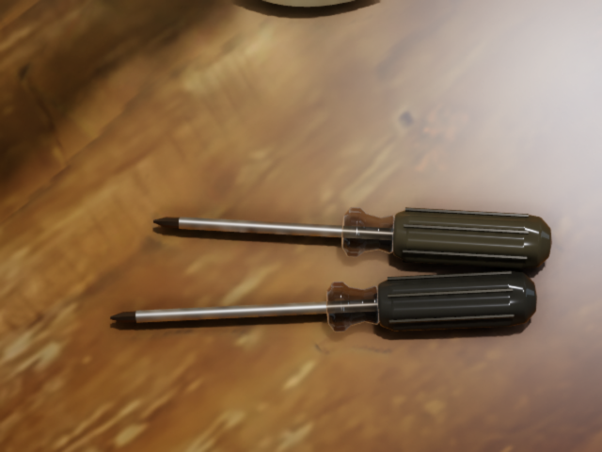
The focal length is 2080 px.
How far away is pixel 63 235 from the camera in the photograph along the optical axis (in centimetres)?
104.1

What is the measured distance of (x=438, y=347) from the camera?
1.02 meters

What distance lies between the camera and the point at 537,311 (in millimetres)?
1020

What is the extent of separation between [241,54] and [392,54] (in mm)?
76

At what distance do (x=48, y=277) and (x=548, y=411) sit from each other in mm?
256

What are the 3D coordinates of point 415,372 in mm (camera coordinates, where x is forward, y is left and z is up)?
(1019, -56, -72)

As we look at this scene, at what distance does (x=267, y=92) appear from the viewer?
1.04 metres

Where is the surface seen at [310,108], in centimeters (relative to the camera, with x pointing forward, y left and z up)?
(104.2, -0.5, 5.9)

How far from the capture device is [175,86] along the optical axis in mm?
1049

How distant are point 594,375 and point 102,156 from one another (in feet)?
0.88

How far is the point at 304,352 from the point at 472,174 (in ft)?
0.40

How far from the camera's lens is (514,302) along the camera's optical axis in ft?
3.27

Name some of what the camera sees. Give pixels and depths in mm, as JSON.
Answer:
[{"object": "screwdriver", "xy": [394, 313], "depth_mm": 1001}]

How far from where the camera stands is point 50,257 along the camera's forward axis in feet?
3.41

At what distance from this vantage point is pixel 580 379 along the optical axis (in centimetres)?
101.4
